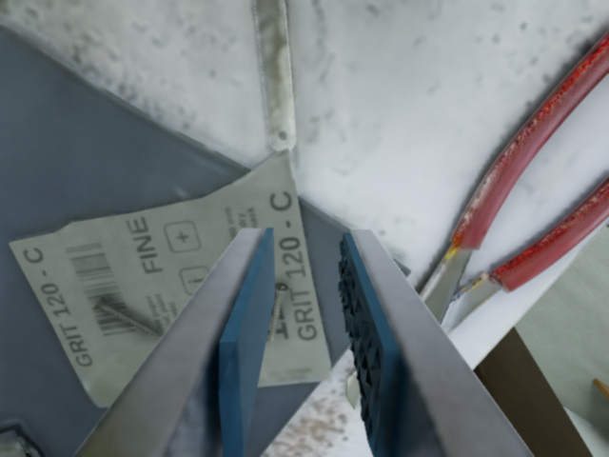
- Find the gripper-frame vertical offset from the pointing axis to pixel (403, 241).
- down: 0.8 inches
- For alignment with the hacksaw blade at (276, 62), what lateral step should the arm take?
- left: 0.5 inches
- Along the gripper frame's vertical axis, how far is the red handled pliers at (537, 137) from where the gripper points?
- up: 1.3 inches
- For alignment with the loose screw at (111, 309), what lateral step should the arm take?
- left: 4.1 inches
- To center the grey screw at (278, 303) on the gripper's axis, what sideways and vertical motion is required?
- left: 0.6 inches, down: 2.0 inches
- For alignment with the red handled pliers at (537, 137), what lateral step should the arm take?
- right: 3.9 inches
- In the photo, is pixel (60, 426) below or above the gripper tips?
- below
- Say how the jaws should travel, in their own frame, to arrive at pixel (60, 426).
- left: 6.2 inches, down: 5.8 inches, forward: 3.4 inches
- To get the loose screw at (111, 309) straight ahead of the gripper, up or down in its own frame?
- down
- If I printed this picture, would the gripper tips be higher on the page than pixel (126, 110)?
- no
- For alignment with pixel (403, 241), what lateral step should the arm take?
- right: 2.0 inches
